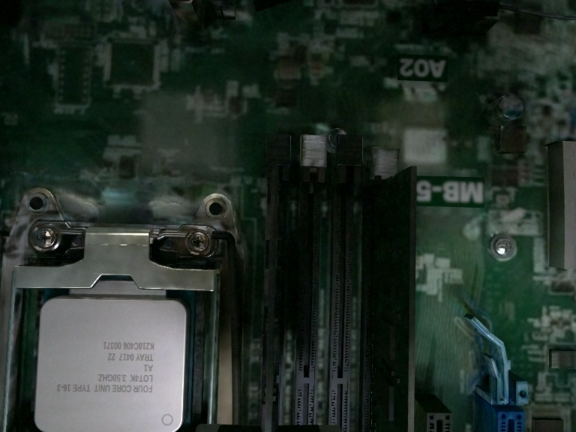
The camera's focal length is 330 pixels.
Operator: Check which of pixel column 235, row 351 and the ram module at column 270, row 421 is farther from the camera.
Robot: pixel column 235, row 351
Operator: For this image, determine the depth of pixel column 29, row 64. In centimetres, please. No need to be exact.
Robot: 11
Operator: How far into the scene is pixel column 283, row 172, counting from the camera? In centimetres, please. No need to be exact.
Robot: 10
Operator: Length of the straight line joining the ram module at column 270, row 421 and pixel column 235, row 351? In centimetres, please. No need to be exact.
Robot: 4
